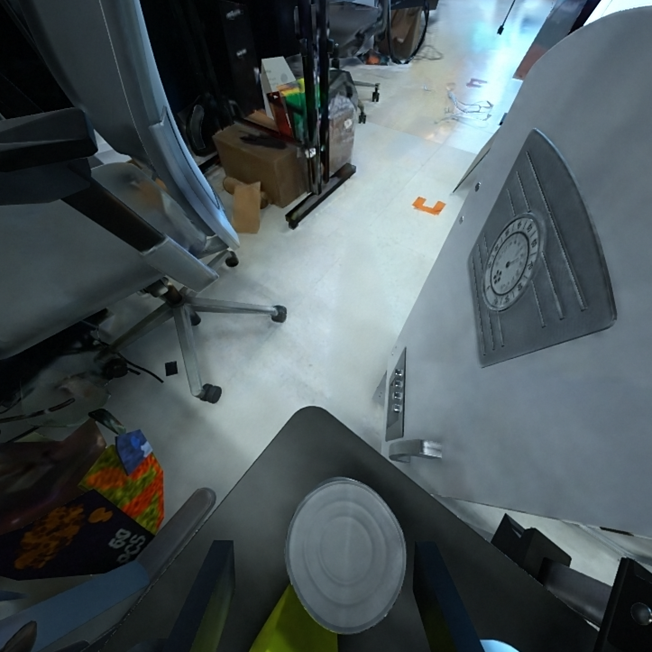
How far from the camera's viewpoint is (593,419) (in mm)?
90

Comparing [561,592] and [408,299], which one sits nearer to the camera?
[561,592]

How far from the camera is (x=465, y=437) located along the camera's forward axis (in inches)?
6.97

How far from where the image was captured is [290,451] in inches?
6.51

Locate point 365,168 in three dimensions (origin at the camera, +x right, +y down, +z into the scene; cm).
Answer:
(24.2, -97.1, 159.9)

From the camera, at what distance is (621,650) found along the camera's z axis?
10.2cm

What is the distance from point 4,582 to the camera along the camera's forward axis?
0.53m

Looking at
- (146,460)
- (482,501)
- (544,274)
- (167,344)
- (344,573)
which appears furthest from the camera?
(167,344)

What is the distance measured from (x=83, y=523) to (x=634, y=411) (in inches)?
30.80

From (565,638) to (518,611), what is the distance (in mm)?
21

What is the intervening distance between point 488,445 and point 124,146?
1.05 metres

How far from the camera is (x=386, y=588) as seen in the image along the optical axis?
3.45 inches

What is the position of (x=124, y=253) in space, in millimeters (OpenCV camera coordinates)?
(-439, -157, 560)

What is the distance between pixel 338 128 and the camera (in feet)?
4.48

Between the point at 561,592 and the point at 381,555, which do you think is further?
the point at 561,592

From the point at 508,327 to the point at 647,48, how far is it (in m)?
0.11

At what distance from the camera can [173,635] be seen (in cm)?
6.5
